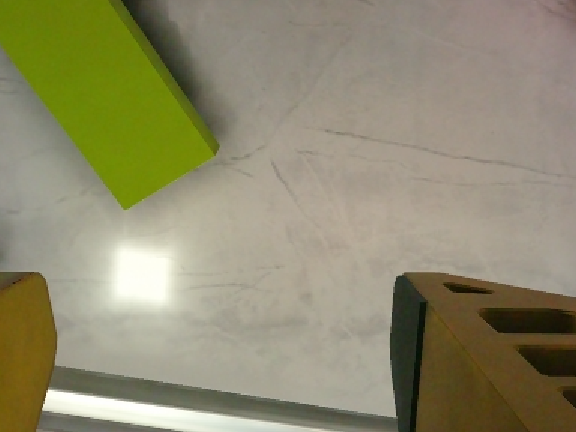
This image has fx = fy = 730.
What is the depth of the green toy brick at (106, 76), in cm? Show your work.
Real size ≈ 3.3 cm
Opposite edges: (54, 116), (151, 44)
Size in pixels = √((151 - 54)² + (116 - 44)²) = 121 px
Depth = focal length · real size / size in pixels = 730 · 3.3 / 121 = 19.9 cm
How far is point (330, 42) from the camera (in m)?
0.20
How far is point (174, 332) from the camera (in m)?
0.24
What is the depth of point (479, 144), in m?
0.21
